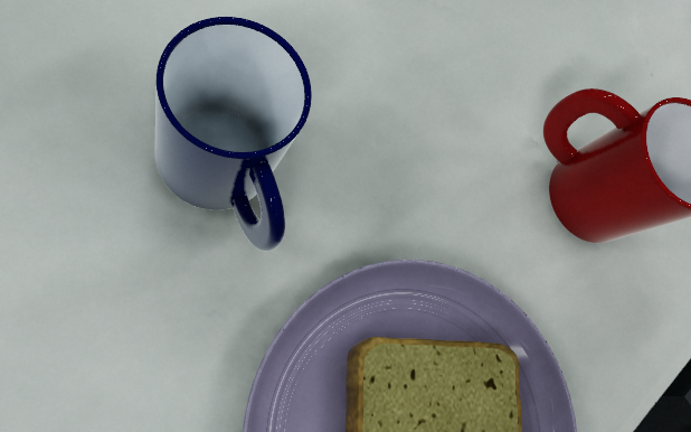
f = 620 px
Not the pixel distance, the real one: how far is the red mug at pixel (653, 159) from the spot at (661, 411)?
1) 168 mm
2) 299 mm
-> 2
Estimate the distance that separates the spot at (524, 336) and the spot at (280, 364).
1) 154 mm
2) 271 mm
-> 1
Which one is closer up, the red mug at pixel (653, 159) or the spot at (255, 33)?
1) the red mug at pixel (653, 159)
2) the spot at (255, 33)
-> 2
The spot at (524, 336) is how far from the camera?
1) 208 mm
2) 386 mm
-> 2
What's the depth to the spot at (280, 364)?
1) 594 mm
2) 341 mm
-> 2
